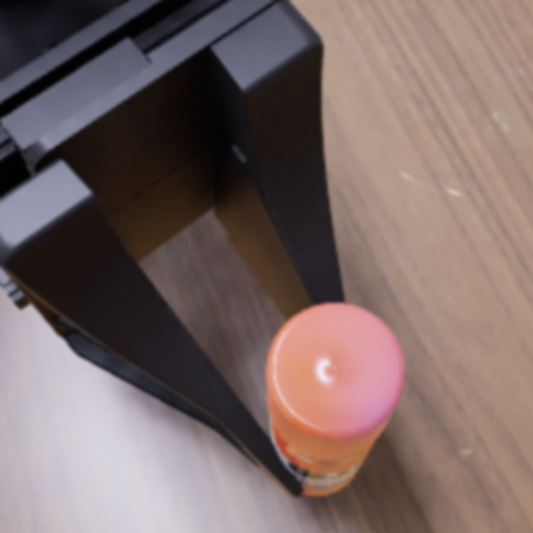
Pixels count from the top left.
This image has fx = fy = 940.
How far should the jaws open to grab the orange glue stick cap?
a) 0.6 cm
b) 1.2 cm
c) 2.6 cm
c) 2.6 cm
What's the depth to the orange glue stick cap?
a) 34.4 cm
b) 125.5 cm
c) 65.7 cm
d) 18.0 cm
d) 18.0 cm
